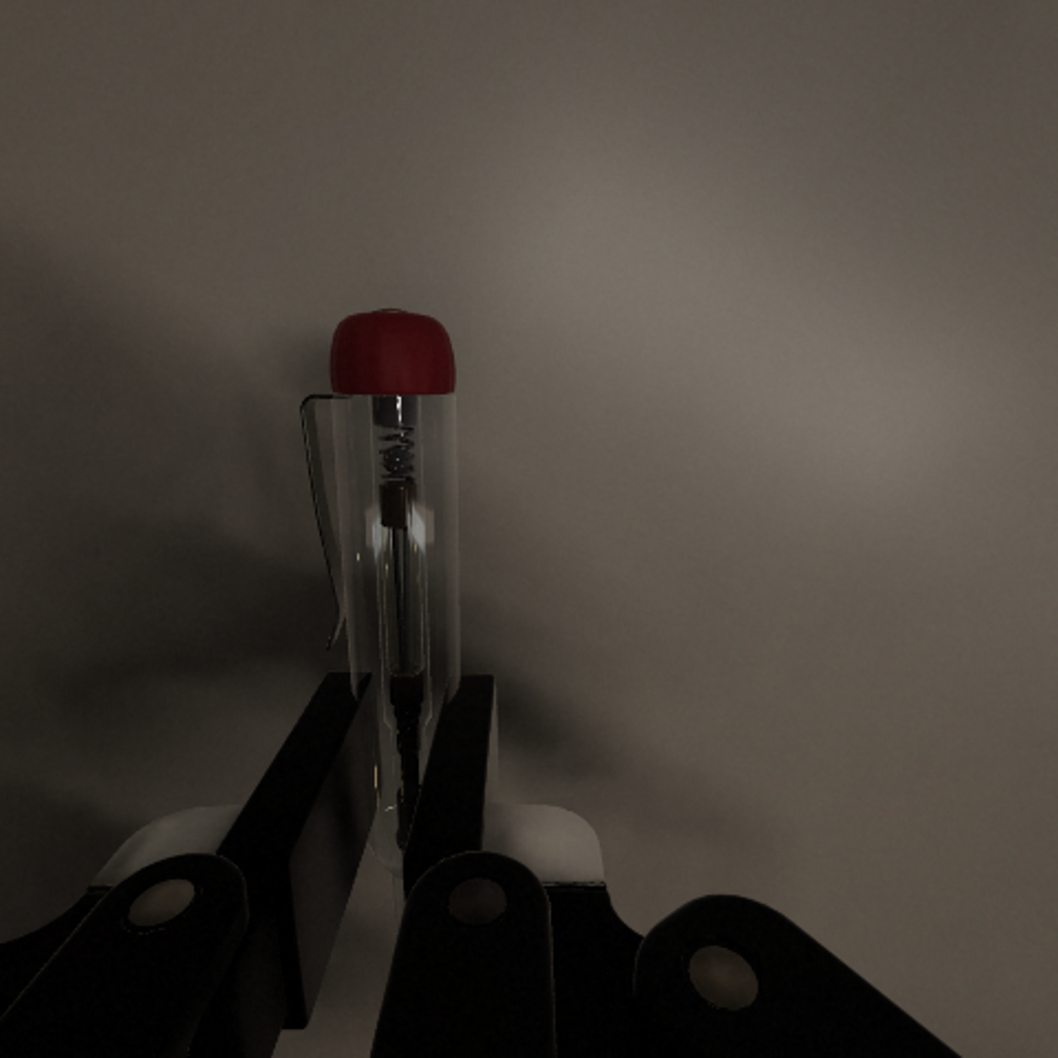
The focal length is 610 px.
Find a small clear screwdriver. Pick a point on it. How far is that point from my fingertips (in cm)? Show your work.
Where the fingertips would meet: pixel (414, 738), depth ≈ 9.5 cm
Small clear screwdriver: pixel (393, 413), depth ≈ 6.9 cm
Ahead = object depth − fingertip depth = 6.9 − 9.5 = -2.6 cm
Right of the fingertips ≈ 0.2 cm
Down from the fingertips ≈ -4.5 cm
Total distance = √(ahead² + right² + down²) = √((-2.6)² + 0.2² + (-4.5)²) = 5.2 cm
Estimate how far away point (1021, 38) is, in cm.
11.1
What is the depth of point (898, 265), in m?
0.121
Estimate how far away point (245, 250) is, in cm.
12.0
